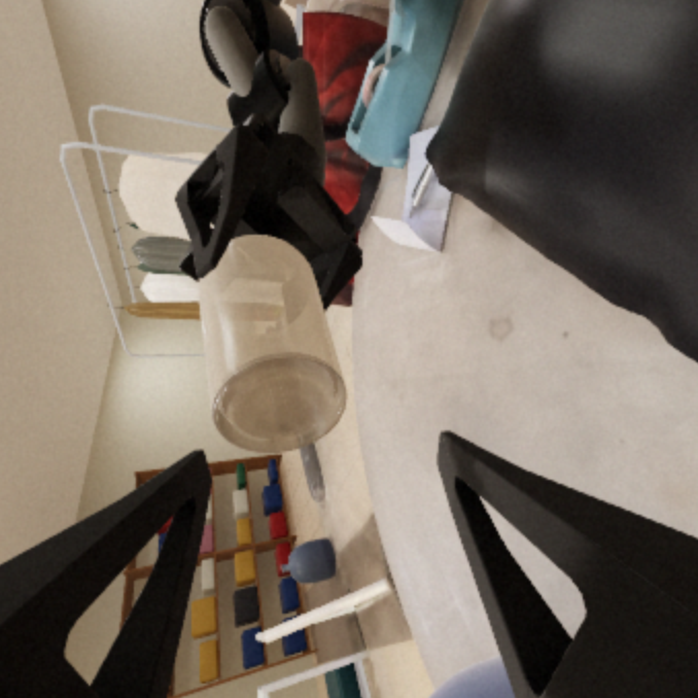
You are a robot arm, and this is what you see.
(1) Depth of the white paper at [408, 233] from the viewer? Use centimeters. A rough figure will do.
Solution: around 37 cm
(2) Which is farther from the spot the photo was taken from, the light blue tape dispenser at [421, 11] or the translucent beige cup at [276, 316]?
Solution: the light blue tape dispenser
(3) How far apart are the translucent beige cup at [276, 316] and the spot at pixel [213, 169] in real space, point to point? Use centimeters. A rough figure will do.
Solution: around 12 cm
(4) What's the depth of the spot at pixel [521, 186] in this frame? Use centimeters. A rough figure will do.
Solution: around 22 cm
